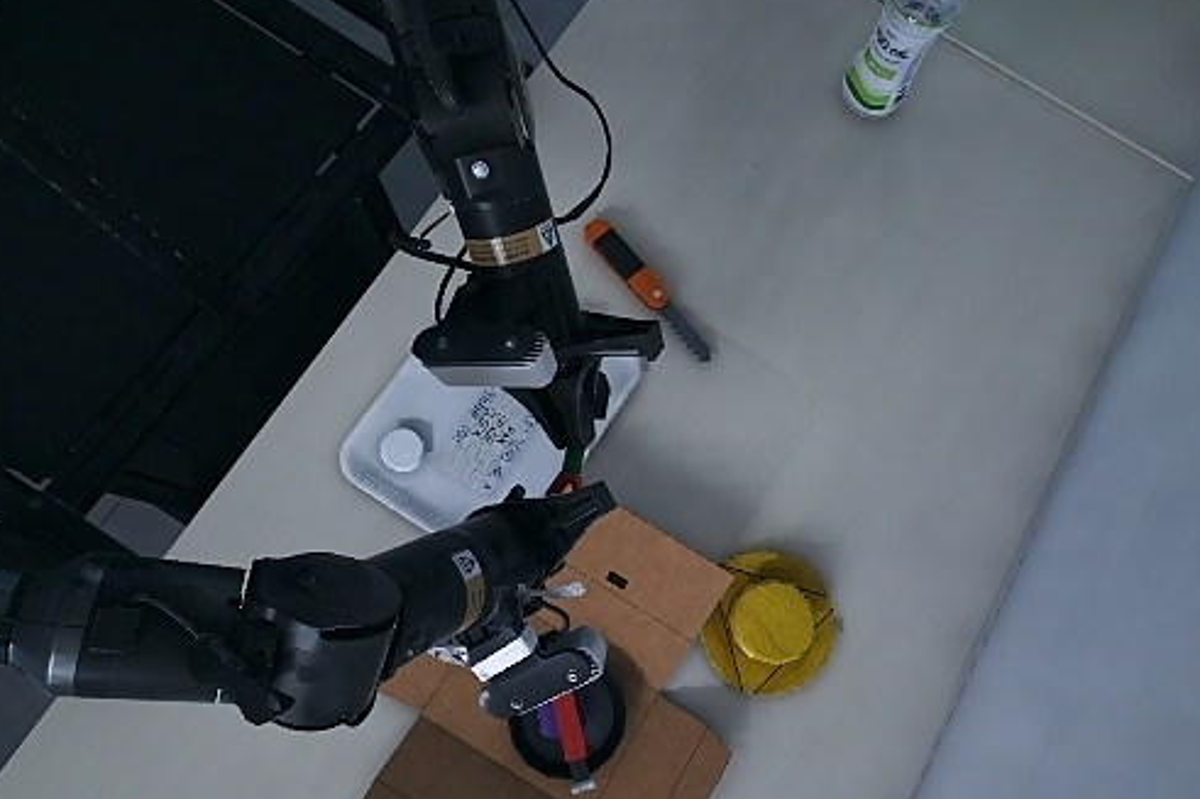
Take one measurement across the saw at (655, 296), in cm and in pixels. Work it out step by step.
Real size ≈ 18.5 cm
Opposite edges: (589, 223), (710, 358)
Apparent size = √((710 − 589)² + (358 − 223)²) = 181 px
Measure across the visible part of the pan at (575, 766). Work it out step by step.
Real size ≈ 9.2 cm
Opposite edges: (528, 764), (625, 715)
Apparent size = √((625 − 528)² + (764 − 715)²) = 109 px
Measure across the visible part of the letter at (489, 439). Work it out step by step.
Real size ≈ 6.1 cm
Opposite edges: (462, 421), (514, 456)
Apparent size = √((514 − 462)² + (456 − 421)²) = 63 px
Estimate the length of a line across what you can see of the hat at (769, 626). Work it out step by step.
Real size ≈ 13.2 cm
Opposite edges: (751, 693), (789, 557)
Apparent size = √((789 − 751)² + (693 − 557)²) = 141 px
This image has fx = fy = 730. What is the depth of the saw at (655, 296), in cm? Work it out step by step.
Distance = focal length × real size ÷ apparent size = 730 × 18.5 ÷ 181 = 74.6 cm
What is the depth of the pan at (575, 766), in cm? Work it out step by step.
Distance = focal length × real size ÷ apparent size = 730 × 9.2 ÷ 109 = 61.6 cm
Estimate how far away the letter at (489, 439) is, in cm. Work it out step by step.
Distance = focal length × real size ÷ apparent size = 730 × 6.1 ÷ 63 = 70.7 cm
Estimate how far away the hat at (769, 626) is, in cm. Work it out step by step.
Distance = focal length × real size ÷ apparent size = 730 × 13.2 ÷ 141 = 68.3 cm
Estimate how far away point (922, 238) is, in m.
0.799
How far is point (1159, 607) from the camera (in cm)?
52.3
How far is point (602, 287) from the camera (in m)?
0.751
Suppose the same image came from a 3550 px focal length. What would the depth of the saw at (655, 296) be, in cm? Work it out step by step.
Distance = focal length × real size ÷ apparent size = 3550 × 18.5 ÷ 181 = 362.8 cm
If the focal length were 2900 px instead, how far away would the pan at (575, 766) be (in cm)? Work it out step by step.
Distance = focal length × real size ÷ apparent size = 2900 × 9.2 ÷ 109 = 244.8 cm
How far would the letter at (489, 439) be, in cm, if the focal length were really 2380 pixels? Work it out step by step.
Distance = focal length × real size ÷ apparent size = 2380 × 6.1 ÷ 63 = 230.4 cm
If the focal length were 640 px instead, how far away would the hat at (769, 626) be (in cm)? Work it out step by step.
Distance = focal length × real size ÷ apparent size = 640 × 13.2 ÷ 141 = 59.9 cm
